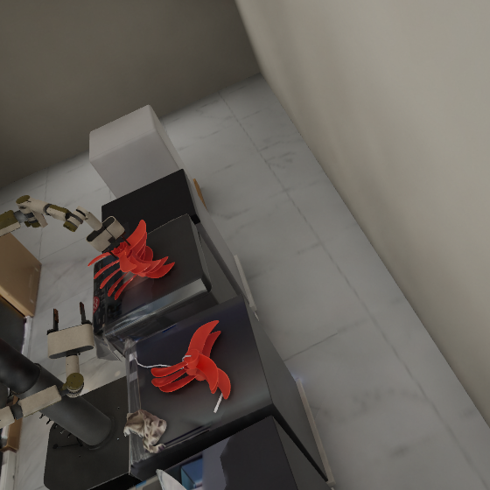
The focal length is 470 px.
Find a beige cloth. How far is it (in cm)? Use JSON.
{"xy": [142, 417], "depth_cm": 183.3}
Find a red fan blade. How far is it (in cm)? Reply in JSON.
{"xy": [122, 252], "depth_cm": 214.9}
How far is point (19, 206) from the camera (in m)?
2.09
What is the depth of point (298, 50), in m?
2.86
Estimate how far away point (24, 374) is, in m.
2.02
